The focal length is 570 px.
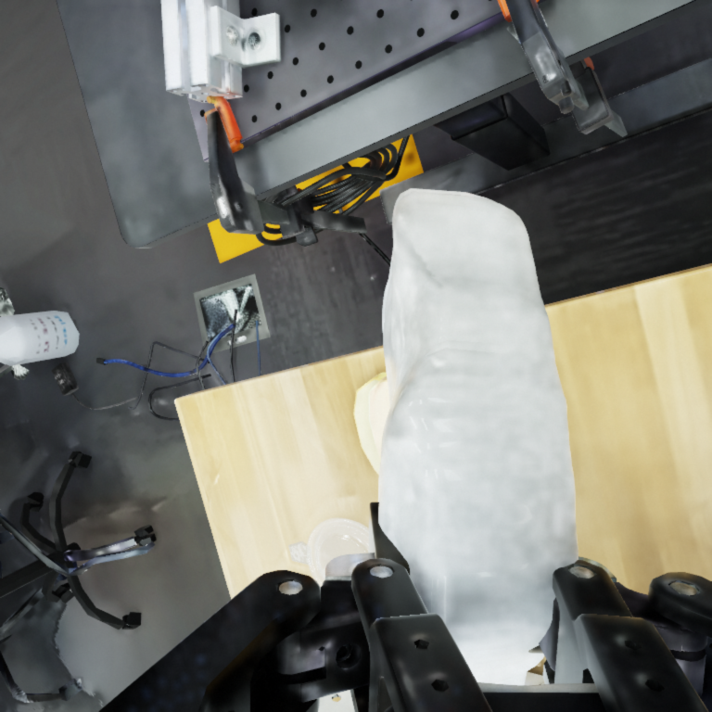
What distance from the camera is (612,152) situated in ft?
3.429

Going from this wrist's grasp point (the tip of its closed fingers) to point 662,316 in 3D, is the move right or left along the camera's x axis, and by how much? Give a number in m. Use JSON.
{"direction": "right", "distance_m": 0.187}

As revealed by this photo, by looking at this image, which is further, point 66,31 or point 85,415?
point 85,415

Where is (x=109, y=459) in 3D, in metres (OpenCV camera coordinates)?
(-0.816, 0.343, 1.897)

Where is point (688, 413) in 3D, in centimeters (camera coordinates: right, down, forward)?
(23.1, 4.0, 39.8)

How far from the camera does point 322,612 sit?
11.4 centimetres

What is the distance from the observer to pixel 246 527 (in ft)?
2.038

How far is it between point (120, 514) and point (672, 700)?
2077 millimetres

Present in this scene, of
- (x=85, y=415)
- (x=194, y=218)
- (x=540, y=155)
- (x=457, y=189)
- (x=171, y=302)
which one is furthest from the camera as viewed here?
(x=85, y=415)

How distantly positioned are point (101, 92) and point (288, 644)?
1.989 ft

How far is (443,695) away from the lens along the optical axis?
78 mm

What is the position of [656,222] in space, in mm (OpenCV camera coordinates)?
(542, -239, 1030)

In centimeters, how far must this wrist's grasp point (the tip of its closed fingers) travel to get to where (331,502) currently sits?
40.8

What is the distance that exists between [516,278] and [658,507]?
34.9cm

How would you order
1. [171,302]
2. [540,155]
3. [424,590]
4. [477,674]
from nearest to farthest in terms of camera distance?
[424,590] → [477,674] → [540,155] → [171,302]

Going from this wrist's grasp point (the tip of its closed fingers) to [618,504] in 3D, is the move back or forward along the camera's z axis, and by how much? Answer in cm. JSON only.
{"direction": "forward", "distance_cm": 26.6}

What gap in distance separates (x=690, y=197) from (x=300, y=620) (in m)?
1.122

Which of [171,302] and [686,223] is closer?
[686,223]

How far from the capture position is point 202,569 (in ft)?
5.806

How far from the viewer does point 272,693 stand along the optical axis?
0.368 ft

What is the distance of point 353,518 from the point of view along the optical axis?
551 mm

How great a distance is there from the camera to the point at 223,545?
0.643 metres

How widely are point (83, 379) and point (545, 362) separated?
199.5 cm

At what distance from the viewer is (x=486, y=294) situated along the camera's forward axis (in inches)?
5.56

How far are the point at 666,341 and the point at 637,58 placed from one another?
839 millimetres

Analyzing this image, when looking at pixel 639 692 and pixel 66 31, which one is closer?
pixel 639 692

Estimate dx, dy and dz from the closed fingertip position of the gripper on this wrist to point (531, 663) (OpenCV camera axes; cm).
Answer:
(2.1, 2.8, -1.6)
